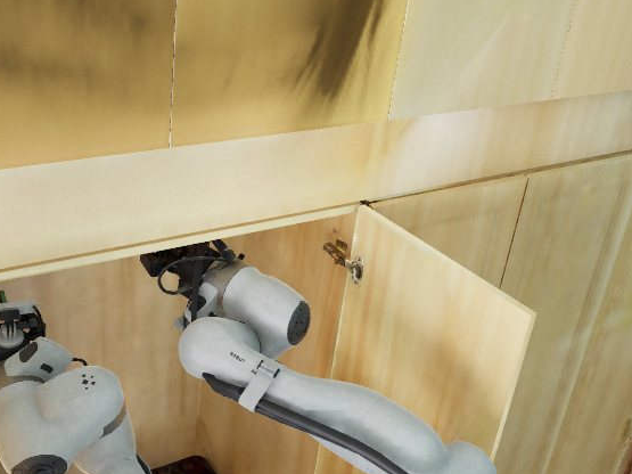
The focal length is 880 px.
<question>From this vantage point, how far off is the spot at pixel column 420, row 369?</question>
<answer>It's about 1.52 metres away.</answer>
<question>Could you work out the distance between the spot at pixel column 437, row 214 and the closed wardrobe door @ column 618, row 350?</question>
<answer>Looks like 0.99 metres.</answer>
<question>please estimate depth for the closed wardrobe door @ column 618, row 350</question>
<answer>Roughly 2.37 metres.</answer>
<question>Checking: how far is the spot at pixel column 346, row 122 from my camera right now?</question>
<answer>I'd estimate 1.44 metres.</answer>
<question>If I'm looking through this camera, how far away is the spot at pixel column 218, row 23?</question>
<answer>It's about 1.22 metres away.</answer>
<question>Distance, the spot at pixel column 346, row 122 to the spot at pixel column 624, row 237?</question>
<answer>Best guess: 0.99 metres.</answer>
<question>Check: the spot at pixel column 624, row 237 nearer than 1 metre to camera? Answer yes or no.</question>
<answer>no</answer>
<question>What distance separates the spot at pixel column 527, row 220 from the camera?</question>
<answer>Approximately 1.84 metres.</answer>
